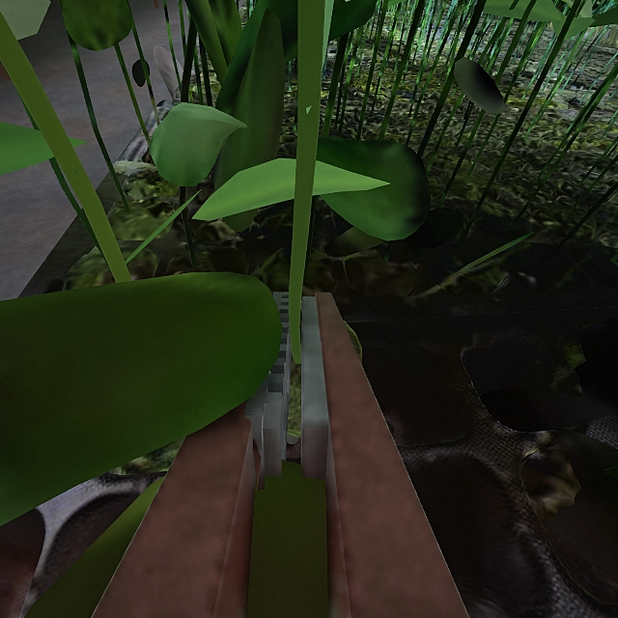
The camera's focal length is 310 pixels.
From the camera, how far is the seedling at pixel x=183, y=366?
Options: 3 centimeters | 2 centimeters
3 centimeters
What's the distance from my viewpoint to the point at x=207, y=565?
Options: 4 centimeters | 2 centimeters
2 centimeters
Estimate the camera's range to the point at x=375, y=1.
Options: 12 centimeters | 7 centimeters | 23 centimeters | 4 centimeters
7 centimeters
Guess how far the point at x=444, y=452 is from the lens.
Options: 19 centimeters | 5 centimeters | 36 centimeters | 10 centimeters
10 centimeters
